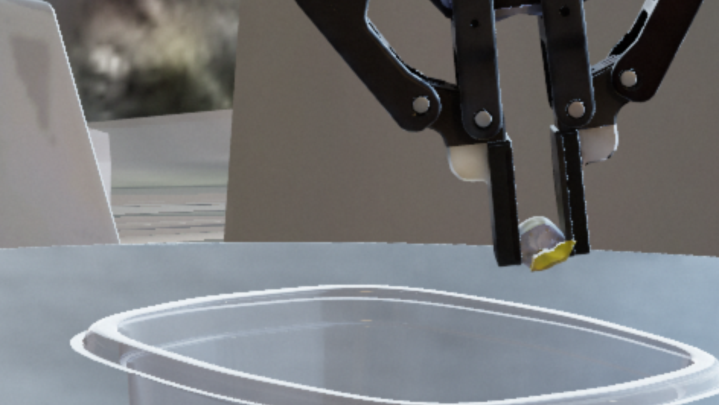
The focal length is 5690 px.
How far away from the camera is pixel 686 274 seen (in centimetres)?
217.2

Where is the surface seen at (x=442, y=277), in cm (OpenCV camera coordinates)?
(3.1, 2.8, 212.8)

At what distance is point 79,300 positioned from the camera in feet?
6.667

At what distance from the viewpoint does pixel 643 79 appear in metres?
1.679

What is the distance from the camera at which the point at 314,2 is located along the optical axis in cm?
167.1

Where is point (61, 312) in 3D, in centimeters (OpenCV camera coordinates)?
(-10.5, 3.9, 200.8)

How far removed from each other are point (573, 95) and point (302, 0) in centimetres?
8.5

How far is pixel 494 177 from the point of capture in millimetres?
1685

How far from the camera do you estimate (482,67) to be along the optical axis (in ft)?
5.498

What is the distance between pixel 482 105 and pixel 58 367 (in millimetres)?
288

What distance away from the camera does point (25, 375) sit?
190.1 centimetres

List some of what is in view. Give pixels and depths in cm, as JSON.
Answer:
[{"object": "clear plastic container", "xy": [451, 392], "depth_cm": 179.7}, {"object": "sweet", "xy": [544, 244], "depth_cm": 168.9}]

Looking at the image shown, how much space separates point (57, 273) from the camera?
2079 mm
